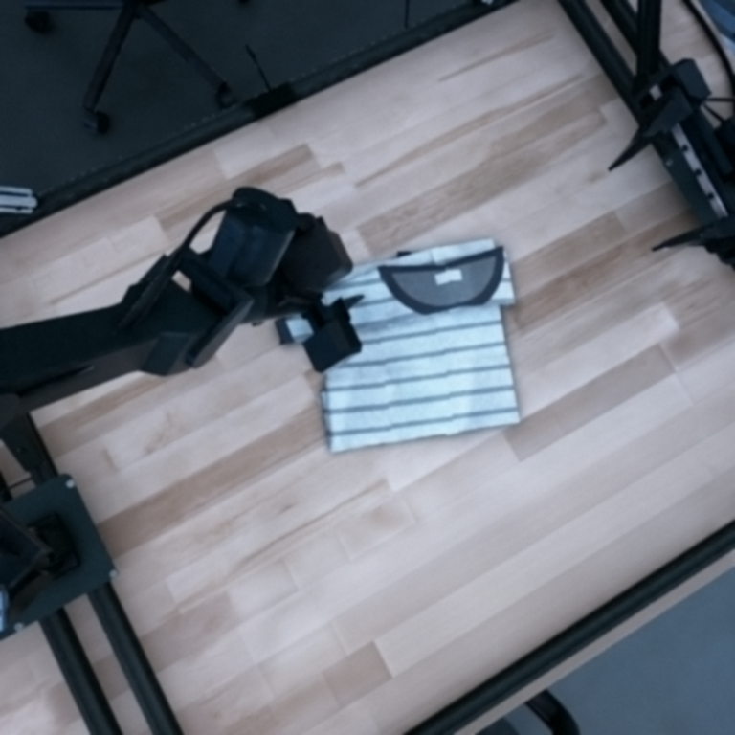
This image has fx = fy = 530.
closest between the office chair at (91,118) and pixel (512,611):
pixel (512,611)
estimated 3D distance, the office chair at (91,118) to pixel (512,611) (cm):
152.5
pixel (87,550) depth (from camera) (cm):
57.0
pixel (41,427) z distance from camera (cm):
60.9
